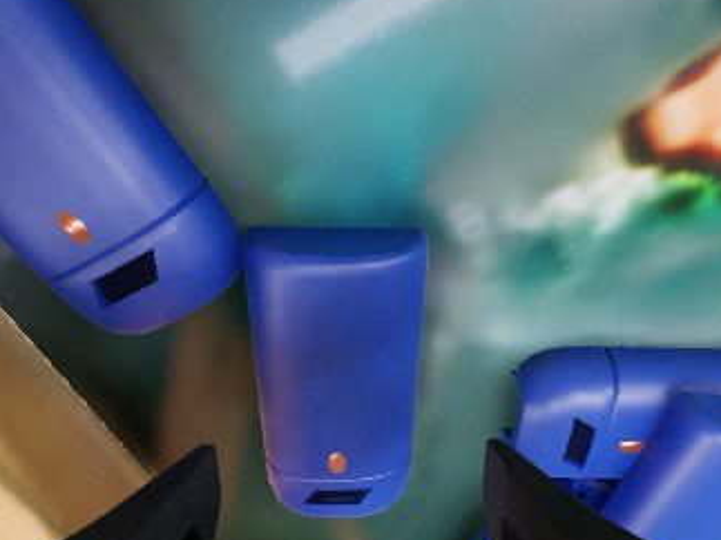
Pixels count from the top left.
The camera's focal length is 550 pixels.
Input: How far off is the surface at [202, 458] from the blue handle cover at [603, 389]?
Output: 9.8 cm
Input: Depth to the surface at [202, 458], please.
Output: 10.1 cm
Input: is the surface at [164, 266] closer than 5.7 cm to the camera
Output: no
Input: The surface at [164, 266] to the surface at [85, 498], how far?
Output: 6.4 cm
